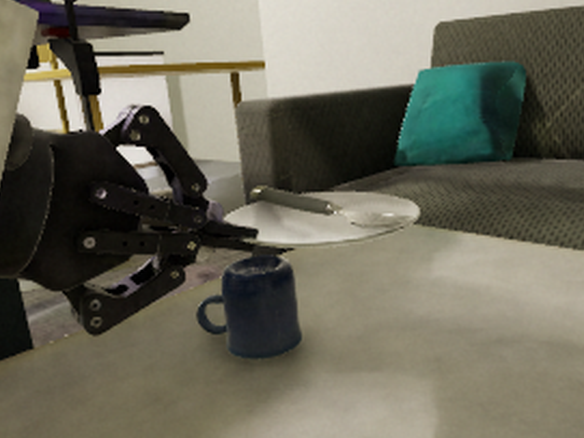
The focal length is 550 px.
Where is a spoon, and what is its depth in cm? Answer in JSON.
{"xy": [289, 201], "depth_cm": 40.5}
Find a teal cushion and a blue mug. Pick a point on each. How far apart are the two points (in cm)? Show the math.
Teal cushion: at (462, 132), depth ~ 114.2 cm
Blue mug: at (251, 333), depth ~ 42.3 cm
Difference across the image ~ 39.0 cm
Depth difference = 114.2 - 42.3 = 71.9 cm
Straight-line distance = sqrt(difference across the image**2 + depth difference**2) = sqrt(39.0**2 + 71.9**2) = 81.8 cm
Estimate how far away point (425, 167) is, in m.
1.156
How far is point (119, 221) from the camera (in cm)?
29.3
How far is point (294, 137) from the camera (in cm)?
106.7
